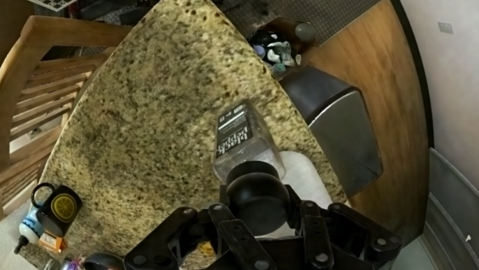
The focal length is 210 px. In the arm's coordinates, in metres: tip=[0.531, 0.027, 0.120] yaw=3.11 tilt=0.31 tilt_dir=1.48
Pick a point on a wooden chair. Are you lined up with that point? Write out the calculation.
Wooden chair: pixel (6, 89)
Where the gripper would land: (245, 144)
Gap right in the picture ≈ -0.407 m
Gap up in the picture ≈ 0.090 m
Picture right, in the arm's axes = (cos(yaw), sin(yaw)) = (cos(3.11), sin(3.11)) = (-1.000, 0.032)
Picture up, in the arm's axes = (-sin(yaw), cos(yaw)) = (-0.032, -1.000)
Move = gap right × picture right + gap up × picture up = -0.407 × (-1.000, 0.032) + 0.090 × (-0.032, -1.000) = (0.404, -0.103) m
Target = tip + move = (0.531, 0.027) + (0.404, -0.103) = (0.935, -0.076) m
Length of the move = √(0.404² + (-0.103)²) = 0.417 m
Lined up (within 0.02 m)? 0.417 ≥ 0.02, so no
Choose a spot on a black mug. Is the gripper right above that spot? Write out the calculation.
Black mug: pixel (52, 210)
Where the gripper would land: (245, 144)
Gap right in the picture ≈ -0.380 m
Gap up in the picture ≈ -0.166 m
Picture right, in the arm's axes = (cos(yaw), sin(yaw)) = (cos(3.11), sin(3.11)) = (-1.000, 0.032)
Picture up, in the arm's axes = (-sin(yaw), cos(yaw)) = (-0.032, -1.000)
Move = gap right × picture right + gap up × picture up = -0.380 × (-1.000, 0.032) + (-0.166) × (-0.032, -1.000) = (0.385, 0.154) m
Target = tip + move = (0.531, 0.027) + (0.385, 0.154) = (0.916, 0.181) m
Length of the move = √(0.385² + 0.154²) = 0.415 m
Lined up (within 0.02 m)? 0.415 ≥ 0.02, so no
